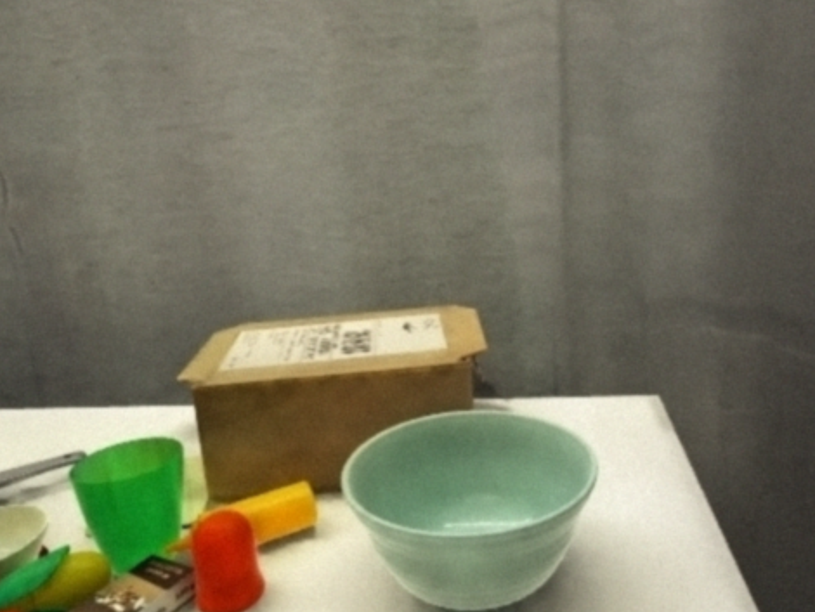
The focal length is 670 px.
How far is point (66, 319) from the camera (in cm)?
107.0
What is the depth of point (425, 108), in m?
0.947
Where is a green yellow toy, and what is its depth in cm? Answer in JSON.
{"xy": [63, 569], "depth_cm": 43.8}
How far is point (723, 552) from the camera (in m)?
0.476
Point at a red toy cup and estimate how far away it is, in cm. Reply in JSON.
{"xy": [233, 578], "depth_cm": 43.8}
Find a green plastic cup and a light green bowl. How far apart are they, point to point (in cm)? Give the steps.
Green plastic cup: pixel (123, 489), depth ≈ 46.3 cm
Light green bowl: pixel (500, 501), depth ≈ 50.8 cm
Offset across the image ≈ 26.3 cm
Depth offset = 50.8 − 46.3 = 4.5 cm
Distance = √(offset across the image² + depth offset²) = √(26.3² + 4.5²) = 26.7 cm
